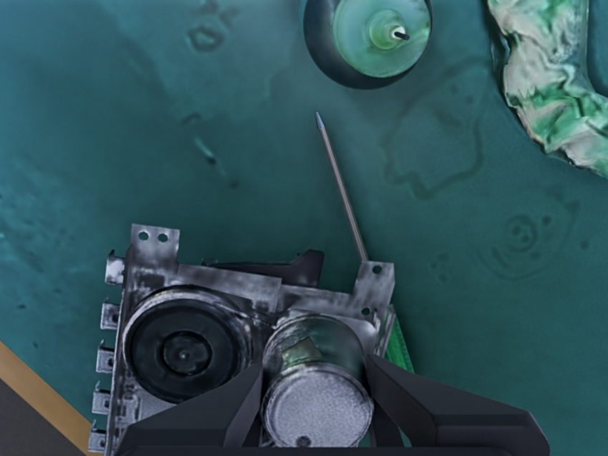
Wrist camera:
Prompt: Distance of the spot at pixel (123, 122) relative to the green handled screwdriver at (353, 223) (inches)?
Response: About 3.7 inches, straight-line.

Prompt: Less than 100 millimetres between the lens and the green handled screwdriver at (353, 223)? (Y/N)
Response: N

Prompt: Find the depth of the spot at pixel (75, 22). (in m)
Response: The spot at pixel (75, 22) sits about 0.228 metres away.

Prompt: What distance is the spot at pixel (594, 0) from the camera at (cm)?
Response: Roughly 22.9 centimetres from the viewpoint.

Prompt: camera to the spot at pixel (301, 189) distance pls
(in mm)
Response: 250 millimetres.

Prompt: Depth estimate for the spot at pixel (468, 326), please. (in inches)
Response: About 10.7 inches from the camera.

